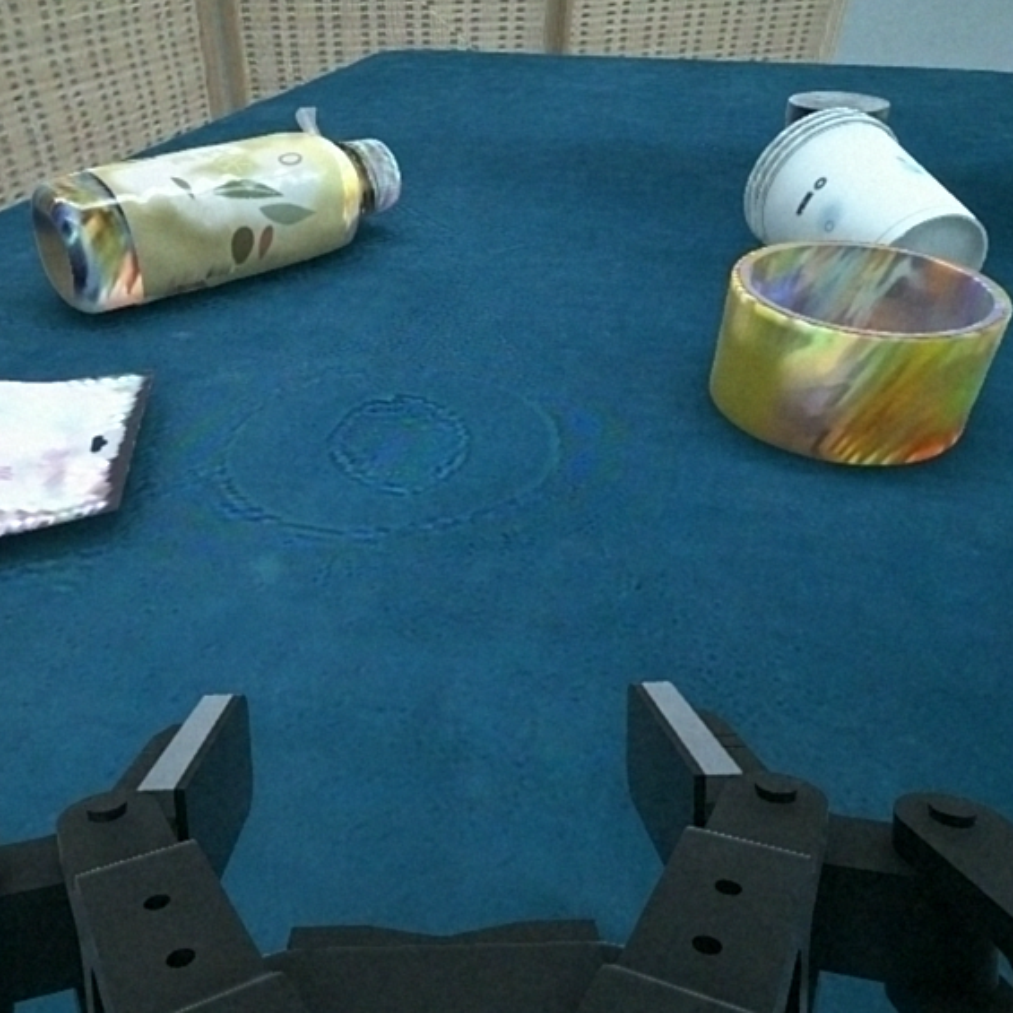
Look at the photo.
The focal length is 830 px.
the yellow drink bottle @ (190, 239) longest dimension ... 17.1 centimeters
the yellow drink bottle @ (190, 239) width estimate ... 6.7 centimeters
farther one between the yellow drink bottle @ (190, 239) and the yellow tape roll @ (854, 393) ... the yellow drink bottle
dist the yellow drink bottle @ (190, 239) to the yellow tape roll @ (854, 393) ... 29.5 centimeters
